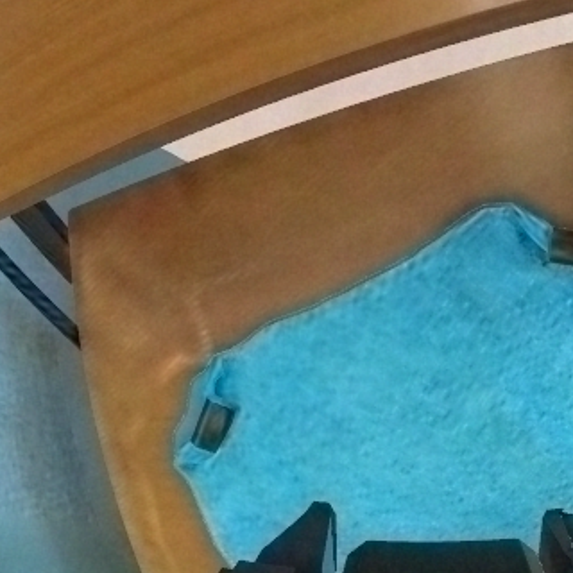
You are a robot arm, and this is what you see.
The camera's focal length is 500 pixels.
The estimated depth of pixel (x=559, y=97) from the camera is 209mm.
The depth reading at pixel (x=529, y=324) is 213mm.
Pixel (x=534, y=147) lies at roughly 214mm from the camera.
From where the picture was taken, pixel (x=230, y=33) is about 139mm away.
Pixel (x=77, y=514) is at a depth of 396mm.
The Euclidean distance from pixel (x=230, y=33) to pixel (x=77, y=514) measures 417mm.
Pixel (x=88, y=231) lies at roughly 326mm from the camera.
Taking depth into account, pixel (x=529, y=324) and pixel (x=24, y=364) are 388mm apart.
